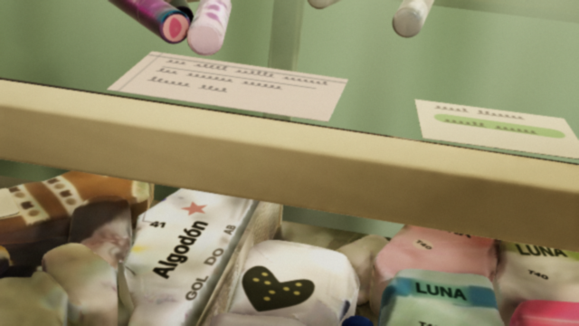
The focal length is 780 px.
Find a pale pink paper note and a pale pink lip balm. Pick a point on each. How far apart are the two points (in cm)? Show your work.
Pale pink paper note: pixel (228, 78), depth ≈ 34.5 cm
Pale pink lip balm: pixel (208, 30), depth ≈ 37.0 cm
Offset across the image ≈ 2.8 cm
Depth offset = 37.0 - 34.5 = 2.5 cm
Total distance = sqrt(offset across the image^2 + depth offset^2) = sqrt(2.8^2 + 2.5^2) = 3.8 cm
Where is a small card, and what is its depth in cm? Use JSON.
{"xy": [482, 128], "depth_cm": 31.7}
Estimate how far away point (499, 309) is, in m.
0.60
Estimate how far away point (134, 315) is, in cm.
57.1
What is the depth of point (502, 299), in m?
0.60
